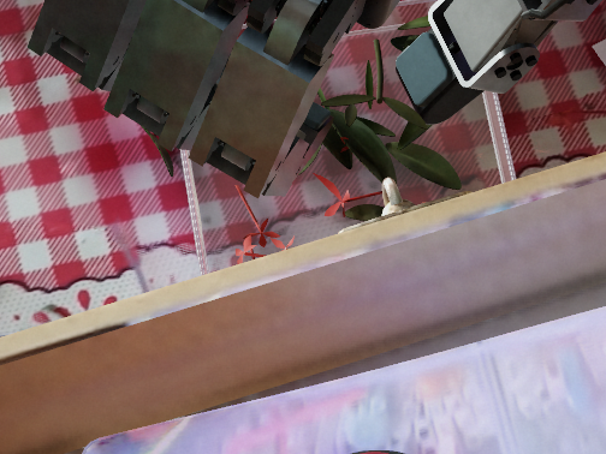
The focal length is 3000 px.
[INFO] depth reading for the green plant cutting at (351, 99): 1.059 meters.
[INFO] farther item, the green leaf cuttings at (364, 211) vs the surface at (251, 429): The green leaf cuttings at (364, 211).
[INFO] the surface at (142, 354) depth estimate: 0.924 meters.
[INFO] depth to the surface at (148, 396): 0.952 meters.
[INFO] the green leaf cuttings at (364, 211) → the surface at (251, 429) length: 0.192 meters.
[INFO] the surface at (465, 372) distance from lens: 0.908 meters.
